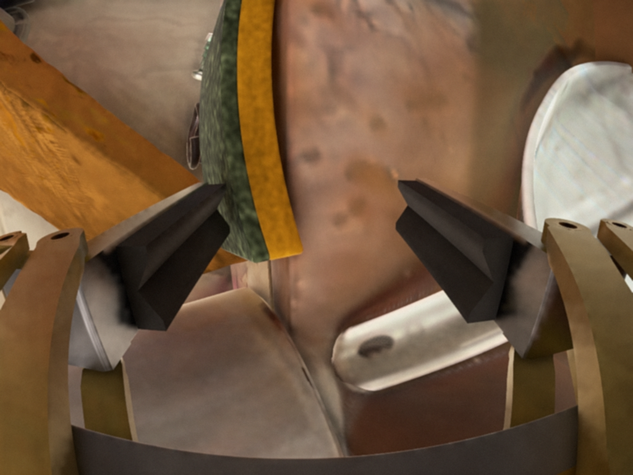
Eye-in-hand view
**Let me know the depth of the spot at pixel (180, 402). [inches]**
4.7 inches

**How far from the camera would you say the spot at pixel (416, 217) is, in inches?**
4.4 inches

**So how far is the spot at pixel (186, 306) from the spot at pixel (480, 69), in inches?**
8.9 inches

